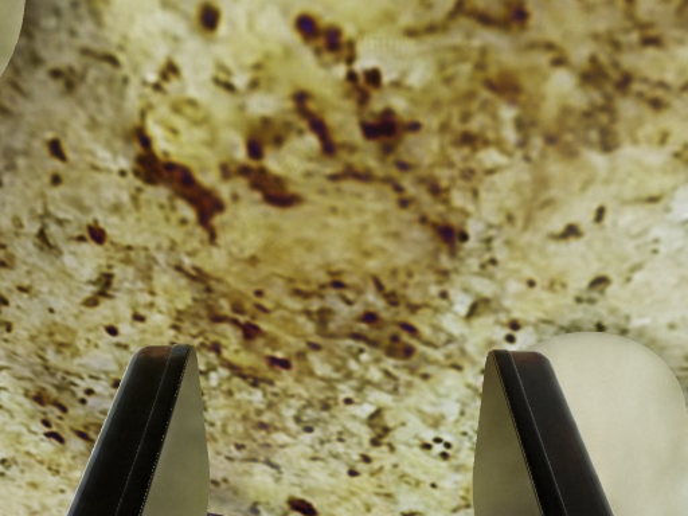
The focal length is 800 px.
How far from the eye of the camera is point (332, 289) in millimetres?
237

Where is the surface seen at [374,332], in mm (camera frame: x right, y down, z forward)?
(9, 23, 243)

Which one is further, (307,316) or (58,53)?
(307,316)

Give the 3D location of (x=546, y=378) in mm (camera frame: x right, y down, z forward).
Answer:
(20, 12, 79)

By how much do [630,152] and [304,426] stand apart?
139mm

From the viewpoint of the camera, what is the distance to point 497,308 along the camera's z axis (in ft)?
0.754

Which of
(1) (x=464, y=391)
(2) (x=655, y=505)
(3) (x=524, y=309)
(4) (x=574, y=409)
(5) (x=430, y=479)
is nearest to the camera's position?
(2) (x=655, y=505)

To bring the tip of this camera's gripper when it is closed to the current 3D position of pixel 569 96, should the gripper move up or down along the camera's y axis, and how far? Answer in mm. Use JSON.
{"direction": "up", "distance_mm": 57}

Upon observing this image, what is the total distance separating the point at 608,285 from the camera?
219mm

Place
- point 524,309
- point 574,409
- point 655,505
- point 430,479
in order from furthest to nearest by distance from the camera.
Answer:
point 430,479, point 524,309, point 574,409, point 655,505

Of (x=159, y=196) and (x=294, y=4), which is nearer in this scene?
(x=294, y=4)

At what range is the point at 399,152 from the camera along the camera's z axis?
0.209m

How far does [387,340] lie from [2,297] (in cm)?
12.8

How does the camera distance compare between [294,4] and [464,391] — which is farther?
[464,391]

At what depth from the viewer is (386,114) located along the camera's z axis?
204 mm

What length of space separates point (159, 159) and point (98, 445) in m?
0.163

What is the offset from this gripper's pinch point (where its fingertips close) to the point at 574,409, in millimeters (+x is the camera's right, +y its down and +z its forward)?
(58, 20, 110)

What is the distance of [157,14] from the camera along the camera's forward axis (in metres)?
0.200

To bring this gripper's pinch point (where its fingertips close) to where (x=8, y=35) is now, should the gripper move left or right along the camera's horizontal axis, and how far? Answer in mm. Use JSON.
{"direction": "left", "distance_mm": 75}

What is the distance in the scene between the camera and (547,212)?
0.690ft

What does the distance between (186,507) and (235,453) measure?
0.693 feet

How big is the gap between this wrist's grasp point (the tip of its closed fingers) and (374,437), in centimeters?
18.2

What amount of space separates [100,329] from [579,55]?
0.171 m

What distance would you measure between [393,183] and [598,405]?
77mm

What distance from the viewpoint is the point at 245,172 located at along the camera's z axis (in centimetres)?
22.1

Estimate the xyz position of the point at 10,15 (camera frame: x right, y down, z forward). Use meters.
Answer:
(-0.074, -0.054, 0.179)

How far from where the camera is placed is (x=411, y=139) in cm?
20.6
